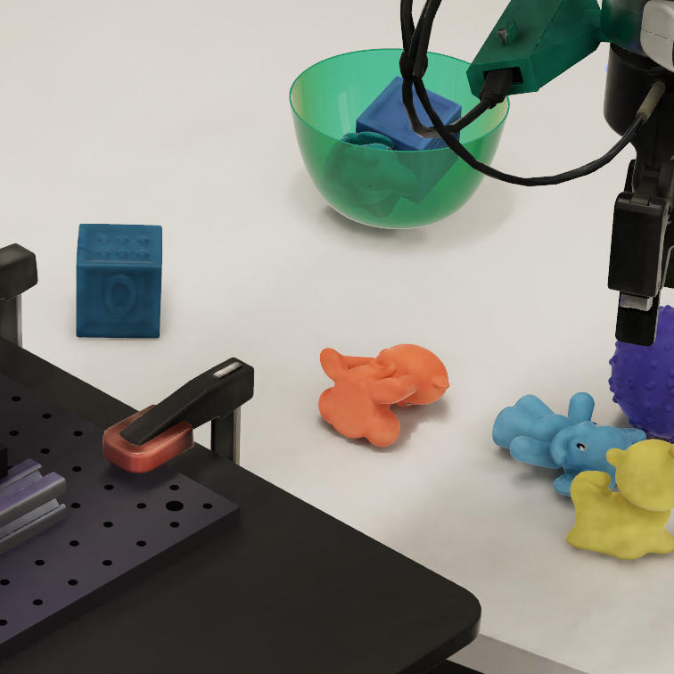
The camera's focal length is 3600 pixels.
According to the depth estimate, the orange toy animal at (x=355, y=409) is 2.2 meters from the camera.
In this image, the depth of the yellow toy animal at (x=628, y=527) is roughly 2.1 meters.
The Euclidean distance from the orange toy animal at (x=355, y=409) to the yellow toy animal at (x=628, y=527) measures 0.2 meters.
